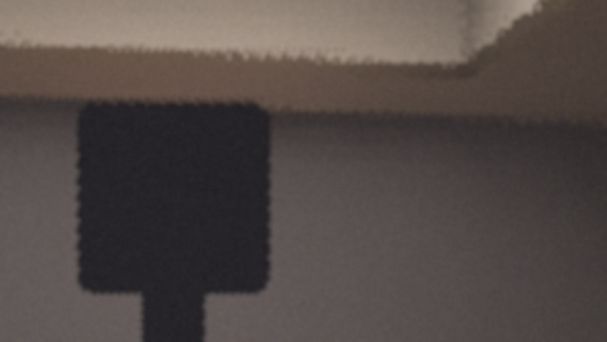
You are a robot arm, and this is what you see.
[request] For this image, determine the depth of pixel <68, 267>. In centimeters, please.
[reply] about 9.6 centimeters
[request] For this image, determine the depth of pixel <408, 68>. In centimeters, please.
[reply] about 10.5 centimeters
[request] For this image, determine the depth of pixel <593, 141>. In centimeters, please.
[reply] about 10.6 centimeters
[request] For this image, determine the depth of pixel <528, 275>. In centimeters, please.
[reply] about 10.3 centimeters
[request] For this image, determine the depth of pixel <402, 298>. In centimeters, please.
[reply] about 10.0 centimeters
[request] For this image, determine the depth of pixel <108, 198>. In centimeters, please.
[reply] about 9.8 centimeters
